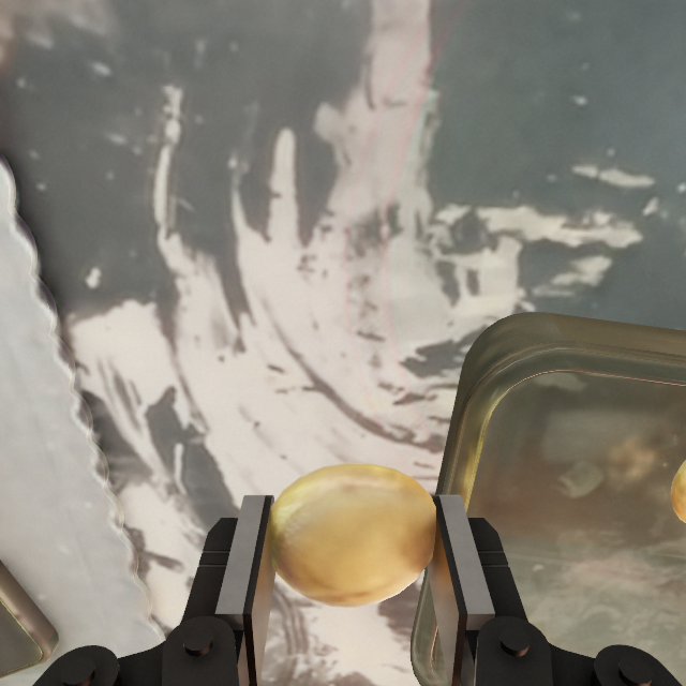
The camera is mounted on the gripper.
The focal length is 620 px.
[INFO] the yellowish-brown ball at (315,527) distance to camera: 0.135 metres
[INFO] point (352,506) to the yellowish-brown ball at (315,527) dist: 0.009 metres
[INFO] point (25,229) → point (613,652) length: 0.219 metres
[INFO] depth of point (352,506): 0.134 metres
